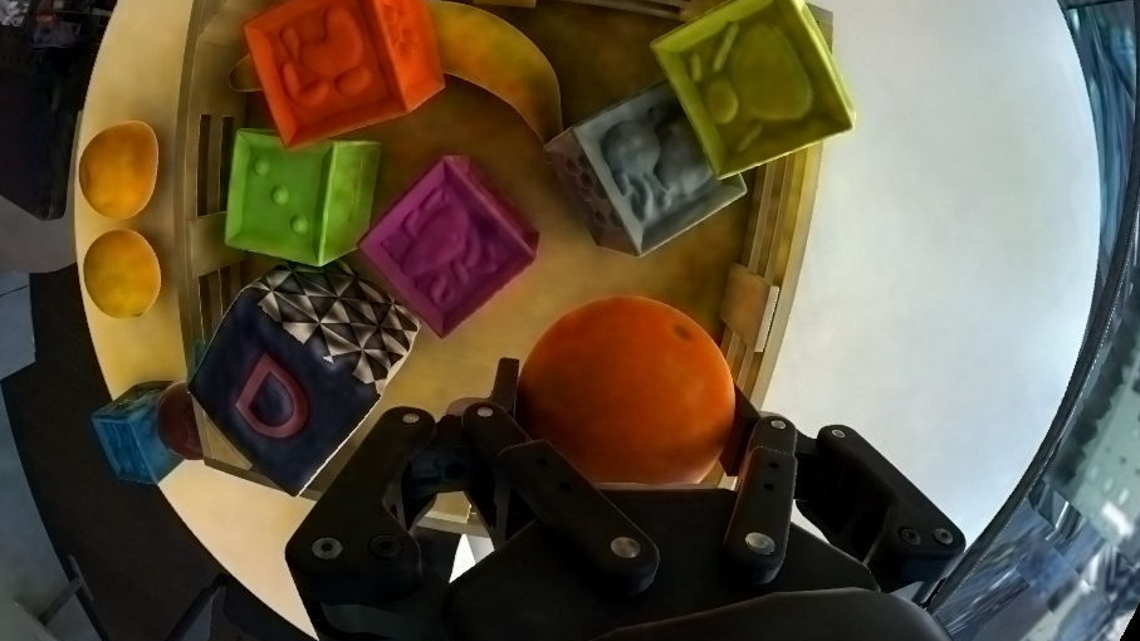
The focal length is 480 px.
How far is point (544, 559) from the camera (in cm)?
7.5
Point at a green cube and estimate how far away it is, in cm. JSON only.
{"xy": [322, 195], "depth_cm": 18.2}
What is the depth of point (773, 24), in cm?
11.6
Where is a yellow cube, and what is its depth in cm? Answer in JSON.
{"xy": [734, 78], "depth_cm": 13.3}
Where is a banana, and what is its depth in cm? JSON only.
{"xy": [512, 76], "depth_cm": 18.9}
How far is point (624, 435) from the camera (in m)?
0.117
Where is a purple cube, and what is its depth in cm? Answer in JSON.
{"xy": [420, 255], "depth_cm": 18.8}
